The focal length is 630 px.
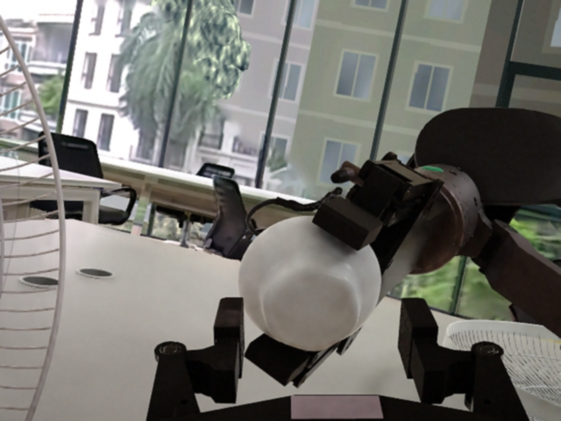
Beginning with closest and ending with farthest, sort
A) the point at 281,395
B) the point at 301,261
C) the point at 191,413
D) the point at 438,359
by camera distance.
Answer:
the point at 191,413
the point at 438,359
the point at 301,261
the point at 281,395

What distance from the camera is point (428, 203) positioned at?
25.4cm

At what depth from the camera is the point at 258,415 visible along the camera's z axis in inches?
5.51

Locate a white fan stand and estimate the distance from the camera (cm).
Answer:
(61, 216), 35.3 cm

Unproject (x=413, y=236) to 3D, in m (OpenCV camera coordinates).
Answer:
(0.057, 0.011, 0.270)

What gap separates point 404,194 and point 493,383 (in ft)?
0.256

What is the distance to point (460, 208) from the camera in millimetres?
334

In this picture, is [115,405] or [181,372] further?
[115,405]

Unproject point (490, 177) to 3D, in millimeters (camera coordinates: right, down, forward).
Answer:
(131, -21, 395)

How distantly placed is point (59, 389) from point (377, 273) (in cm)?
43.8

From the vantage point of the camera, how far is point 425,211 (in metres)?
0.258

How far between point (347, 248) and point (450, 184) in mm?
156

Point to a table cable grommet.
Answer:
(88,271)

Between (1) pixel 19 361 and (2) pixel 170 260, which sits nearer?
(1) pixel 19 361

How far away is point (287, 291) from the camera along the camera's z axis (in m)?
0.202

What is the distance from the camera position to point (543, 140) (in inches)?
15.76

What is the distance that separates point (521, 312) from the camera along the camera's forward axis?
5.202 ft

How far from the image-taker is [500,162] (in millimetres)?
398

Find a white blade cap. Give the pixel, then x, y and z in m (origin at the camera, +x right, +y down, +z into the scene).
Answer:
[283, 294], at (0.001, 0.027, 0.203)

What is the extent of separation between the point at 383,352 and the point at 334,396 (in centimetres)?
77.3
